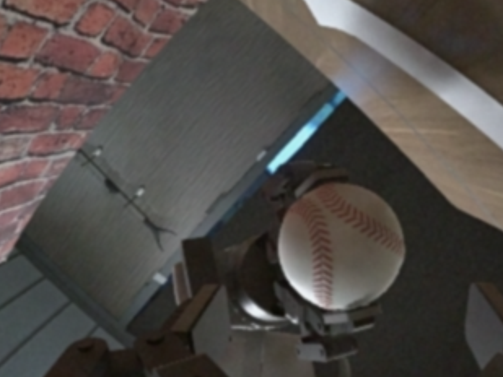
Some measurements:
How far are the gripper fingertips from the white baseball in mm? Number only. 68
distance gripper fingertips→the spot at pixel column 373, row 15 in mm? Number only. 285
